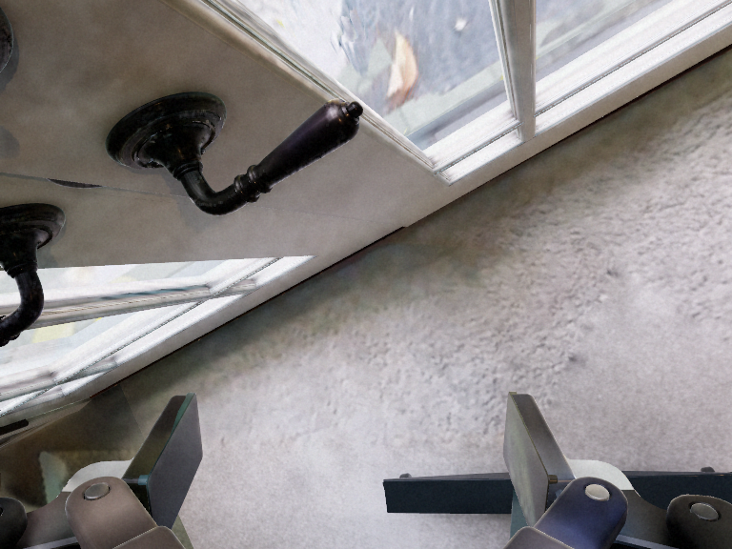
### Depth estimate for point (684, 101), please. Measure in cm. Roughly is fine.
104

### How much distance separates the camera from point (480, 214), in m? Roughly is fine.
1.15

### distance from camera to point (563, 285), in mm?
1113

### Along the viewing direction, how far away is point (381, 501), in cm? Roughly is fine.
124

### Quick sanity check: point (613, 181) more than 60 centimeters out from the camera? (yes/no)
yes

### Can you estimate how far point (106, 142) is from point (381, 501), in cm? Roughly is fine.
111

